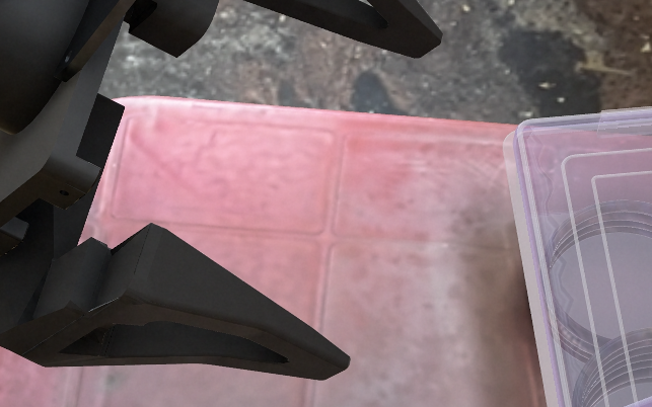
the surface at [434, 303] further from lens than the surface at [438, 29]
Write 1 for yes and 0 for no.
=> 1
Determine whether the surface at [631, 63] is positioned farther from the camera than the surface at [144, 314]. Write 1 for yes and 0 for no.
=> 1
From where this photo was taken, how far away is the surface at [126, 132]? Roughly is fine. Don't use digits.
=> one hundred two centimetres
